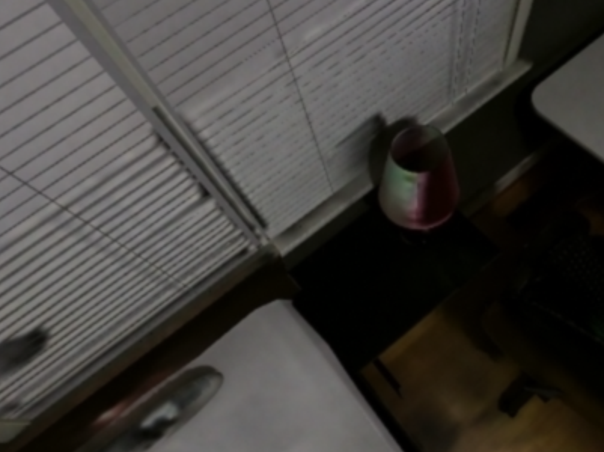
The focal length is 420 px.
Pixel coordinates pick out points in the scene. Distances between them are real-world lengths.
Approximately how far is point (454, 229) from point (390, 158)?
399 mm

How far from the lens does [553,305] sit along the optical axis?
45.64 inches

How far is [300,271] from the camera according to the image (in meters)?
1.199

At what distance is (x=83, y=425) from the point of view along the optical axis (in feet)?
3.262

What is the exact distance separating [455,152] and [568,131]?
32.7 centimetres

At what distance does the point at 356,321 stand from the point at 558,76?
3.065 feet

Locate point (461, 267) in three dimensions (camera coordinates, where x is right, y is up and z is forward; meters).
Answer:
(0.434, -0.114, 1.086)

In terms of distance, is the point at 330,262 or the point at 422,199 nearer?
the point at 422,199

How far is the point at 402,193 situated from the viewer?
0.886 m

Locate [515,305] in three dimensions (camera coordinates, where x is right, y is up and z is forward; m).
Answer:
(0.394, -0.146, 0.717)

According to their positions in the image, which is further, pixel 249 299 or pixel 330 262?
pixel 330 262

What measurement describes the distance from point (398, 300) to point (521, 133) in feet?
3.025

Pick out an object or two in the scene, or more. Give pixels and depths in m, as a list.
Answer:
- bedside lamp (402,205): 0.914 m

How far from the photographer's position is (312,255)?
3.980 ft

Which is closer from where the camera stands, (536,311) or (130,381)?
(536,311)

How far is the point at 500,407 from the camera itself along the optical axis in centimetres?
144.4

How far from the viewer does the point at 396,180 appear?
2.860 feet

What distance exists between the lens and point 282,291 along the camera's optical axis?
1114 mm
